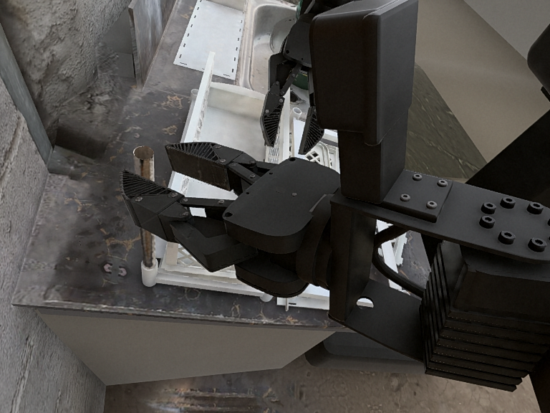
* **camera-to-dark marble board at 153,19 distance (cm):** 72.0
* **measured depth of the spot at pixel 387,336 (cm):** 19.7
* **the spot at pixel 22,391 distance to camera (cm):** 44.3
* **lens-to-spot at pixel 183,358 distance (cm):** 83.9
